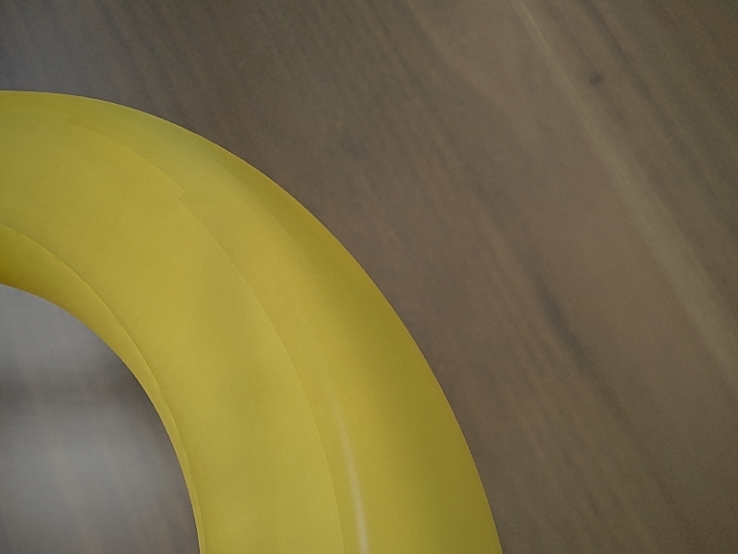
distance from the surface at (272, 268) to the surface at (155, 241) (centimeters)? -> 1.6 centimeters
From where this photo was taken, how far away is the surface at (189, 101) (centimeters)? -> 23.1 centimeters
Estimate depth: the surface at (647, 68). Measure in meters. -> 0.253 meters
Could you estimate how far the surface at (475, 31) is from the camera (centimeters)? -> 25.0 centimeters
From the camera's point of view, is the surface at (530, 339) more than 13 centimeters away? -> yes
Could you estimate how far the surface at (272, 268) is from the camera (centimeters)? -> 9.4 centimeters
